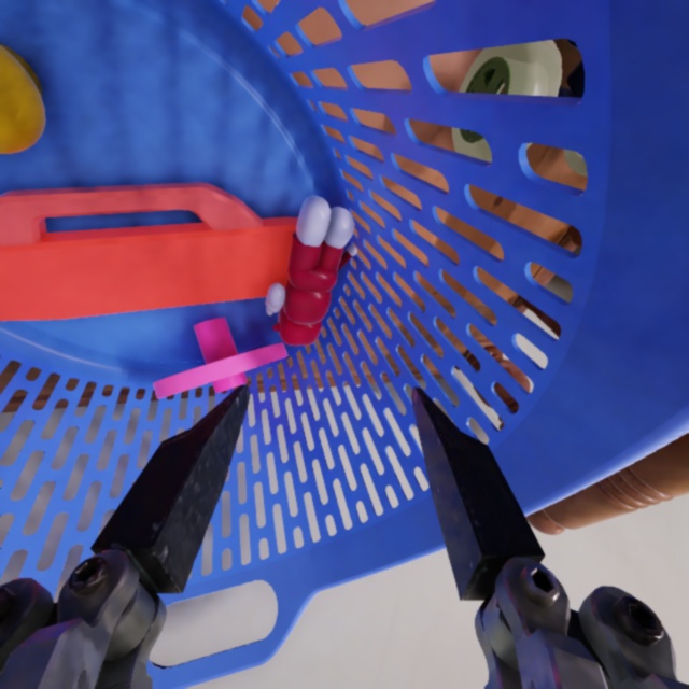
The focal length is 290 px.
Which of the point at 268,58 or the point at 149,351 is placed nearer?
the point at 268,58

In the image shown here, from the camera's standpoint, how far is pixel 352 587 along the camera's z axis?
34.7cm

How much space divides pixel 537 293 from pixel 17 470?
1.388 feet

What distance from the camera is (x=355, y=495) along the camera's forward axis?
0.898 ft

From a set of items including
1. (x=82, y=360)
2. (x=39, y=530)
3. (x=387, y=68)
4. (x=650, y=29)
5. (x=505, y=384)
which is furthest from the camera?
(x=82, y=360)

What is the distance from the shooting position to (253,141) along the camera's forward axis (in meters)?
0.225

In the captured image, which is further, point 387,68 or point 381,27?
point 387,68

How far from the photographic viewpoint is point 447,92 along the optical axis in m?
0.076

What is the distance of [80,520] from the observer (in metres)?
0.338

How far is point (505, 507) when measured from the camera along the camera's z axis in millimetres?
63

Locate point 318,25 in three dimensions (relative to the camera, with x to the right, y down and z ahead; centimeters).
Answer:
(-1.7, -20.9, 19.2)

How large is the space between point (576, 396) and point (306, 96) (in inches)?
8.84

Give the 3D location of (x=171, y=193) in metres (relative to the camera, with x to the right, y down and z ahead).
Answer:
(-0.130, -0.114, 0.221)

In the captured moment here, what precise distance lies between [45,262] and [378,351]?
281mm

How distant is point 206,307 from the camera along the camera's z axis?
0.325m

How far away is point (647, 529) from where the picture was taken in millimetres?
464

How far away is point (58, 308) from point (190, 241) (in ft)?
0.459

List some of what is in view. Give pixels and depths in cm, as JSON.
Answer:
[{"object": "blue basket", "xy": [245, 113], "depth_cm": 21.2}]
